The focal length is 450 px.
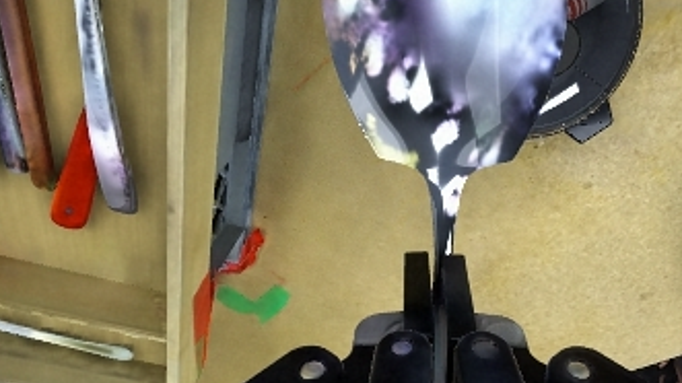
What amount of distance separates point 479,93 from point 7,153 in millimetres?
268

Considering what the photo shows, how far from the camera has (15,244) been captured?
329 mm

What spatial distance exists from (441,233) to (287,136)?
0.275 metres

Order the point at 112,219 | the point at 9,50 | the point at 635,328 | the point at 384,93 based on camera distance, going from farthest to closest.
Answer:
the point at 635,328 → the point at 112,219 → the point at 9,50 → the point at 384,93

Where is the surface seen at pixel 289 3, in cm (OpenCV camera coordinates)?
(-3.0, -13.3, 34.0)

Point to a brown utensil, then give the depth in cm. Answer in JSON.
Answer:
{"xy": [27, 116], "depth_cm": 26.8}

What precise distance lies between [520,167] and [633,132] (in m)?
0.093

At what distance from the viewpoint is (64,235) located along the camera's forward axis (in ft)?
1.045

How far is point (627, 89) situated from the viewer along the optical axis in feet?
1.035

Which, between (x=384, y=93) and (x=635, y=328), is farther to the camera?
(x=635, y=328)

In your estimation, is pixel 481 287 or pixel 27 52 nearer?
pixel 27 52

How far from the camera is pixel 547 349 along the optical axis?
452 mm

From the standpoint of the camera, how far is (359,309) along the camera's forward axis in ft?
1.541

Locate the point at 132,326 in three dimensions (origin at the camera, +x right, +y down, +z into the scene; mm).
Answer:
(-123, 85, 301)

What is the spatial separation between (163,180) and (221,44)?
0.090 meters

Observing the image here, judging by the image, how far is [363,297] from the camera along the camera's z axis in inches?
18.13

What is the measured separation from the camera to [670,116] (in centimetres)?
31.7

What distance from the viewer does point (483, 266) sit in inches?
16.38
